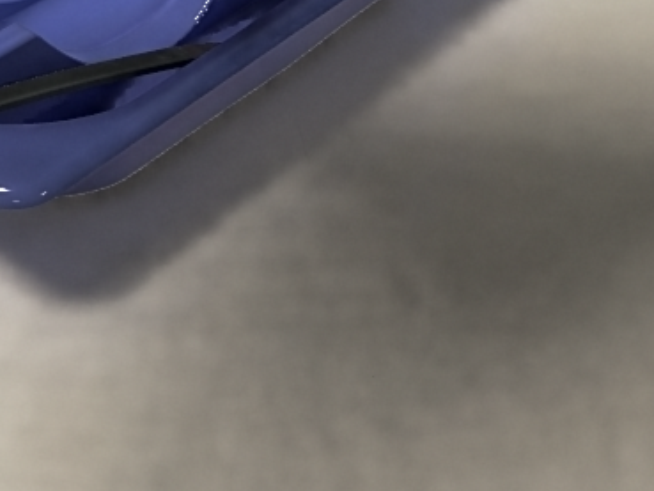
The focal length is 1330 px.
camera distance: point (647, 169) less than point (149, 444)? No.
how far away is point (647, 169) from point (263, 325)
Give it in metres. About 0.177 m apart.
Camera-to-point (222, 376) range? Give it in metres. Depth: 0.456 m.
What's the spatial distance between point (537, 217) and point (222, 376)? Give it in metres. Roughly 0.144 m.
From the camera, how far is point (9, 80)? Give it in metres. Point (9, 80) sits about 0.511 m away.
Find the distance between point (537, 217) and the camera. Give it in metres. That's 0.518 m.
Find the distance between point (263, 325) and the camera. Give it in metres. It's 0.474 m away.
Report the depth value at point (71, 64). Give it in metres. 0.532 m from the camera.
